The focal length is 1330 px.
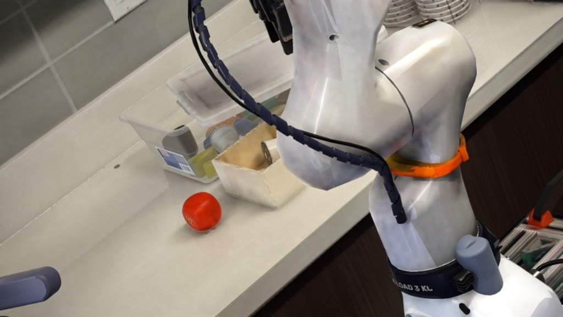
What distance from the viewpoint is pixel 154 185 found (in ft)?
7.204

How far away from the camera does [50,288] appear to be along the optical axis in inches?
50.84

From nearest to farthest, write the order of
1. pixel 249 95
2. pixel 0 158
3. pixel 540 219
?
pixel 249 95 → pixel 540 219 → pixel 0 158

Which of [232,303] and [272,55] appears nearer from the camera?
[232,303]

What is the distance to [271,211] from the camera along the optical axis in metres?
1.965

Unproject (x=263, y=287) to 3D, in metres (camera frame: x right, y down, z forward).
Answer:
(-0.025, 0.176, 1.820)

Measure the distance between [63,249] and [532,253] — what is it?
2.564 feet

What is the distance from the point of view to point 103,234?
211.5 cm

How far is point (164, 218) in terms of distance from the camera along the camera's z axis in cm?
207.8

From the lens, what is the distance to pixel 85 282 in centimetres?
199.9

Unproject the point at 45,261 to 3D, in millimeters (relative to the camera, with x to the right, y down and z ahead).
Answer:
(-375, 164, 2111)

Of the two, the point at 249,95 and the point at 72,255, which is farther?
the point at 72,255

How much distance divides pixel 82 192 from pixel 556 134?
807 millimetres

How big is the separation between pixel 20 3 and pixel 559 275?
3.402ft

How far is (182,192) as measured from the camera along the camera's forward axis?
7.000ft

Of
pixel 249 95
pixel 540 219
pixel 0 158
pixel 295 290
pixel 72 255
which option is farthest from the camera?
pixel 0 158

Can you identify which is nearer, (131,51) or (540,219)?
(540,219)

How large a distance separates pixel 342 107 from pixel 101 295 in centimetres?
69.1

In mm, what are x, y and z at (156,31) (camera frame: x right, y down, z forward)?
(-224, -229, 2389)

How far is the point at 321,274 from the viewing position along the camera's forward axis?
1.907m

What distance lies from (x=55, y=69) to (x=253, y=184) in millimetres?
493

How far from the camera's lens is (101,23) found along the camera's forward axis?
2316 millimetres

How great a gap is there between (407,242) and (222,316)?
37.8 centimetres
